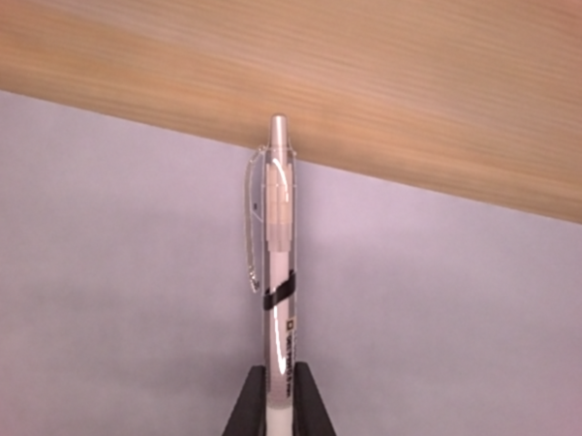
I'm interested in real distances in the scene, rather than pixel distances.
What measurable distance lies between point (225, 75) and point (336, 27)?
1.96 inches

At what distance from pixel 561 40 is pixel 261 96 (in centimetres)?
13.4

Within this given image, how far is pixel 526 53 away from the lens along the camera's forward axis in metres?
0.121

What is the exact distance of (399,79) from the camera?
11.7cm

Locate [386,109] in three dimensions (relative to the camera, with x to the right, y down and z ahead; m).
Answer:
(0.041, -0.047, 0.118)

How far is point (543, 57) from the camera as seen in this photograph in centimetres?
12.2

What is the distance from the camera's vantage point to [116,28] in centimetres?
10.4

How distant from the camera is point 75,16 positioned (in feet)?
0.336

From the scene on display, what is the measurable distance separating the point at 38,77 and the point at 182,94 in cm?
5.5

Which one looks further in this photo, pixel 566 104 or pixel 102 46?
pixel 566 104

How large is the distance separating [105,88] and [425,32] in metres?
0.134

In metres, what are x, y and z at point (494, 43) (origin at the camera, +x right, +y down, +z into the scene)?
(0.088, -0.076, 0.119)

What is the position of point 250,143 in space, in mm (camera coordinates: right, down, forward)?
(-17, -32, 115)

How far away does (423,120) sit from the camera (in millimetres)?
120

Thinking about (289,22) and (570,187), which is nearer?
(289,22)

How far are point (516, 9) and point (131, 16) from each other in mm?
160

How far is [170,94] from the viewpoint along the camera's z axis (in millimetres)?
109

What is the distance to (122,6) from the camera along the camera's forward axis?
0.103 m

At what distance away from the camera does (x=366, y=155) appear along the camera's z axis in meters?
0.120

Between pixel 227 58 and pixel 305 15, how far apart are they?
3.6 centimetres
